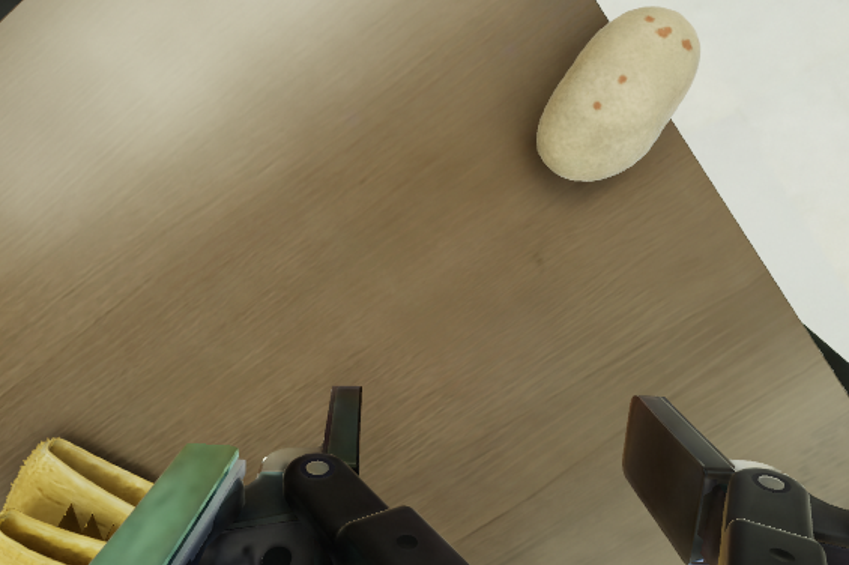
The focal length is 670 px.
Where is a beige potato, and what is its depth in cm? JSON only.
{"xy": [628, 87], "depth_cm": 21.4}
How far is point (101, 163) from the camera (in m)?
0.264
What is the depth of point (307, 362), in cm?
28.4
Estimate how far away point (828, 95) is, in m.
0.907
